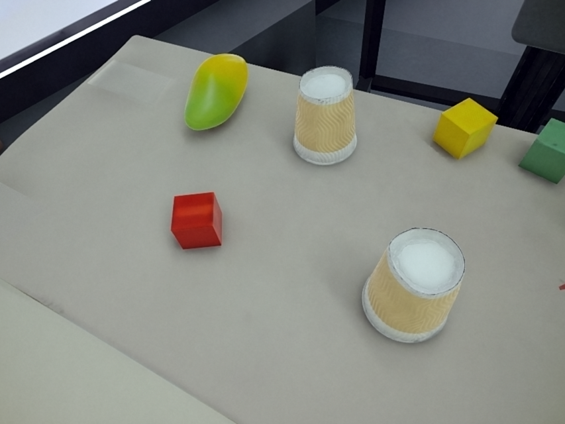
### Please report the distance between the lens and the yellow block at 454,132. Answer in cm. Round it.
Approx. 40 cm

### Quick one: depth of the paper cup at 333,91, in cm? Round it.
Approx. 37 cm

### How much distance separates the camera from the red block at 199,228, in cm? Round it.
Approx. 35 cm

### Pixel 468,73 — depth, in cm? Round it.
Approx. 164 cm

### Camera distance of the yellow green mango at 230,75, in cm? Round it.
Approx. 45 cm

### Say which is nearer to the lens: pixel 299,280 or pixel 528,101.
Pixel 299,280

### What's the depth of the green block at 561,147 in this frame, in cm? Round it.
Approx. 36 cm

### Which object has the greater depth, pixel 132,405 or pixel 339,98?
Pixel 339,98

